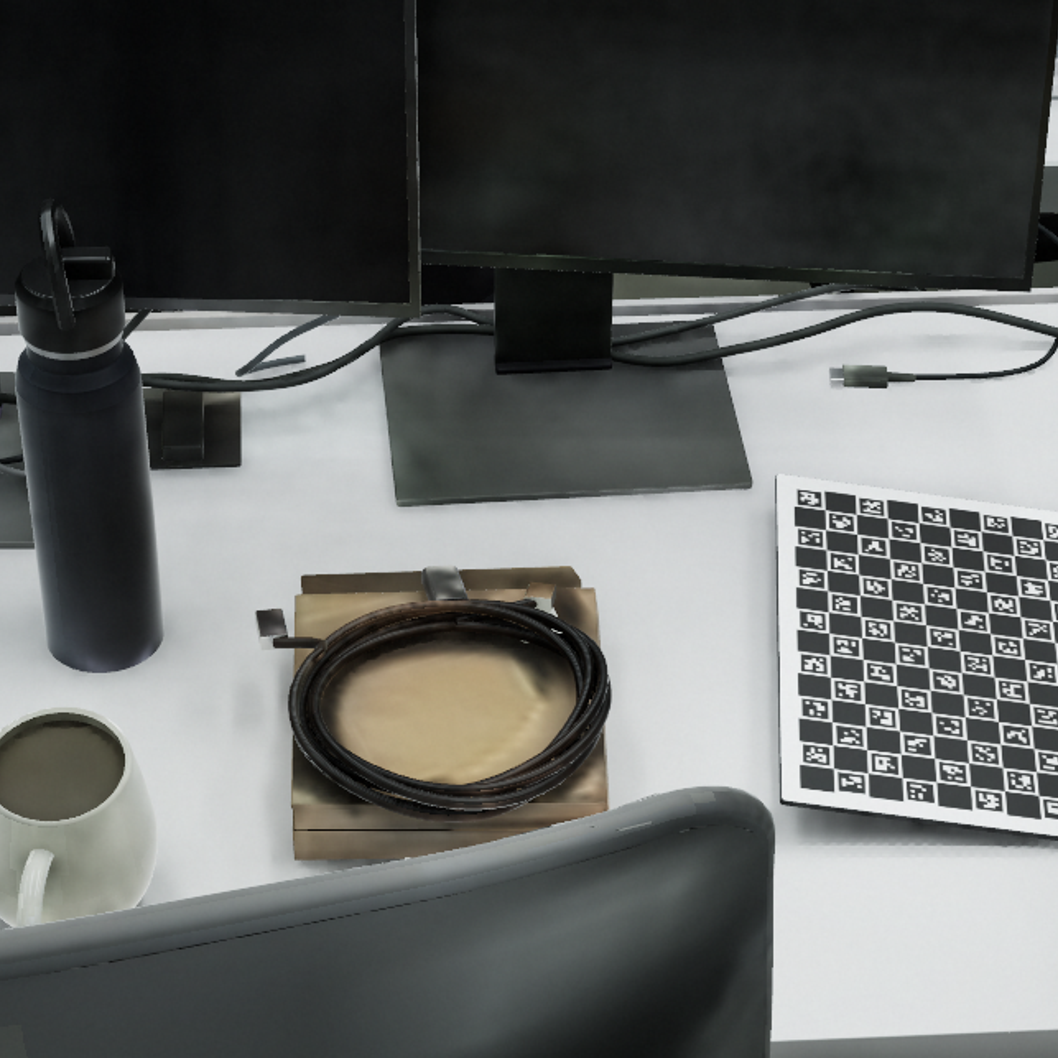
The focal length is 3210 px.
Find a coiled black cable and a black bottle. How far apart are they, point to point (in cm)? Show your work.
Coiled black cable: at (471, 612), depth ≈ 187.1 cm
Black bottle: at (109, 606), depth ≈ 188.5 cm
Offset in the image plane ≈ 21.3 cm
Depth offset = 188.5 - 187.1 = 1.4 cm
Total distance = √(offset in the image plane² + depth offset²) = √(21.3² + 1.4²) = 21.3 cm
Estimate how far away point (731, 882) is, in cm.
147.0
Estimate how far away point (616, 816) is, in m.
1.367
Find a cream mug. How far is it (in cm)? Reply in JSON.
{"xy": [41, 853], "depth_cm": 168.4}
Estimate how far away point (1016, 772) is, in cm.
184.9
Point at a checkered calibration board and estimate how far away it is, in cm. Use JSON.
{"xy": [877, 695], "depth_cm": 188.2}
